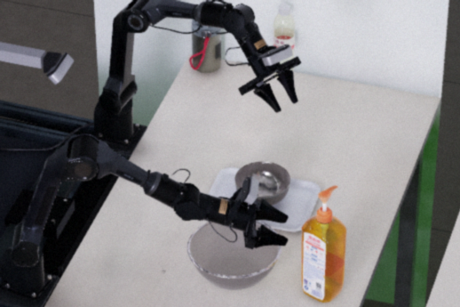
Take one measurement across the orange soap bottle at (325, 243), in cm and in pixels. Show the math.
Real size ≈ 10.2 cm
Opposite edges: (301, 243), (346, 243)
Apparent size = 346 - 301 = 45 px
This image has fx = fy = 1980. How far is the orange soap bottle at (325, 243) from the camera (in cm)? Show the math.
Distance = focal length × real size / apparent size = 1980 × 10.2 / 45 = 448.8 cm
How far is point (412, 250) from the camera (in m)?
5.441
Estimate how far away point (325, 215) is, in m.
4.445
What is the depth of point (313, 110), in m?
5.142
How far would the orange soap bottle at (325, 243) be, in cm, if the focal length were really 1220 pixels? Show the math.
Distance = focal length × real size / apparent size = 1220 × 10.2 / 45 = 276.5 cm
